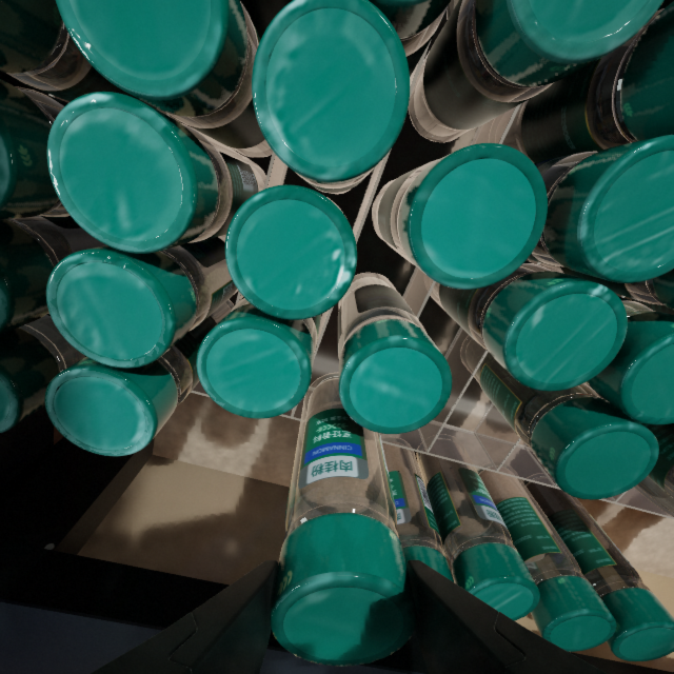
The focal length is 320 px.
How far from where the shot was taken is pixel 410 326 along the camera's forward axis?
4.73 inches

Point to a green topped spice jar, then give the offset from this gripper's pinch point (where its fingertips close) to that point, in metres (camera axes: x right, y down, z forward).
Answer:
(341, 600), offset (-0.003, -0.005, -0.018)

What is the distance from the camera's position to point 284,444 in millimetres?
278

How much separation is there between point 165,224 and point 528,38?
0.11m

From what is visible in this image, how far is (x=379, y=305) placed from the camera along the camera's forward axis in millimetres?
141

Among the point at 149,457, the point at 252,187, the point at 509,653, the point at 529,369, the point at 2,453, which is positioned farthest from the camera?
the point at 149,457

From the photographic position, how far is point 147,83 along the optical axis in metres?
0.08

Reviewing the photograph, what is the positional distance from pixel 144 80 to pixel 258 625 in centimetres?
14.1

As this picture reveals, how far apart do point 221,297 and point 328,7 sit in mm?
111

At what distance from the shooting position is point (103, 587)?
16.2 cm

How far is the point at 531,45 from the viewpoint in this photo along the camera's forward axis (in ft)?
0.26

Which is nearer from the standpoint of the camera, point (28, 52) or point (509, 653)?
point (509, 653)

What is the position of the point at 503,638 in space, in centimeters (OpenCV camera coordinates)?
(3.1, 5.7, 6.0)

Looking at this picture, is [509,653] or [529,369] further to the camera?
[529,369]

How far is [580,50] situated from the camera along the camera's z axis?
8.0cm

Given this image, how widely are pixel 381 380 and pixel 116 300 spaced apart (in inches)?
3.65

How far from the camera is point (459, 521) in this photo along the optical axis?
19.9 cm

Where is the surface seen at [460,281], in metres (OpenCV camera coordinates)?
(0.040, -0.018, 0.102)
